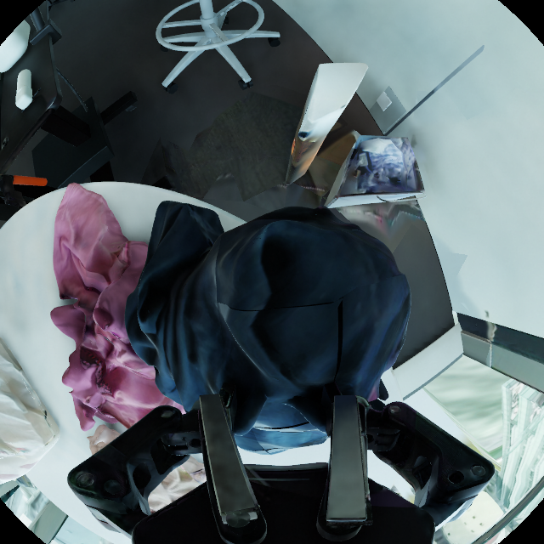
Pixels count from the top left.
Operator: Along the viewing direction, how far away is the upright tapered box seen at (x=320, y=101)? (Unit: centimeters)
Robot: Roughly 45.8 centimetres.
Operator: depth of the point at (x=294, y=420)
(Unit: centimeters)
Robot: Roughly 12.1 centimetres.
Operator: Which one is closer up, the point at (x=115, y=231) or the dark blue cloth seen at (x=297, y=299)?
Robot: The dark blue cloth seen at (x=297, y=299).
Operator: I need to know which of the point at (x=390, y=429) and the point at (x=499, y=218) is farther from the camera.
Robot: The point at (x=499, y=218).
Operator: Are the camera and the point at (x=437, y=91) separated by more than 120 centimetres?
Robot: No.
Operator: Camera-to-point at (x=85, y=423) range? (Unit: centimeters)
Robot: Roughly 18.1 centimetres.
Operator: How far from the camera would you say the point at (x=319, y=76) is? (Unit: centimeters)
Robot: Roughly 45.1 centimetres.
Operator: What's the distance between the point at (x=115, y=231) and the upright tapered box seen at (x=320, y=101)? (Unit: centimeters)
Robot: Roughly 50.4 centimetres.
